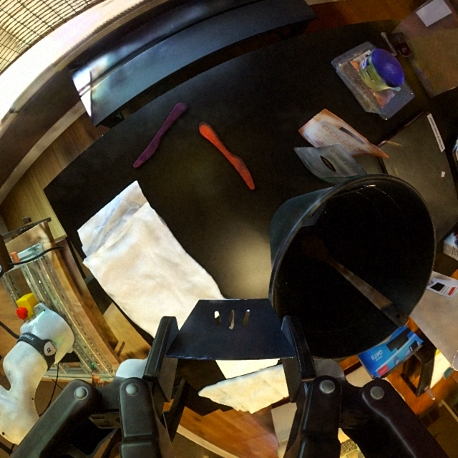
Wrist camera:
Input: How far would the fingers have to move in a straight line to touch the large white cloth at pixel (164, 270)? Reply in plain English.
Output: Straight-line range from the fingertips to the large white cloth at pixel (164, 270): 431 millimetres.
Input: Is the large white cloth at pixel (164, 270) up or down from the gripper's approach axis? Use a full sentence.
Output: In the end effector's frame, the vertical direction toward the large white cloth at pixel (164, 270) is down.
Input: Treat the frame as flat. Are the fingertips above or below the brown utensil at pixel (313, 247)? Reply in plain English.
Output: In the frame, the fingertips are below the brown utensil at pixel (313, 247).
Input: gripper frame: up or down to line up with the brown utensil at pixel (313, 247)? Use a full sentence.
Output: In the end effector's frame, pointing straight at the brown utensil at pixel (313, 247) requires the gripper to move down.
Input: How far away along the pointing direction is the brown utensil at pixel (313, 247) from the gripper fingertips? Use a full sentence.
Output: Measured along the approach axis, the fingertips are short of the brown utensil by 358 millimetres.
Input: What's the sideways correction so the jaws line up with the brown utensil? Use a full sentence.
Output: In the left-right direction, the brown utensil is displaced from the claw by 187 millimetres to the right.
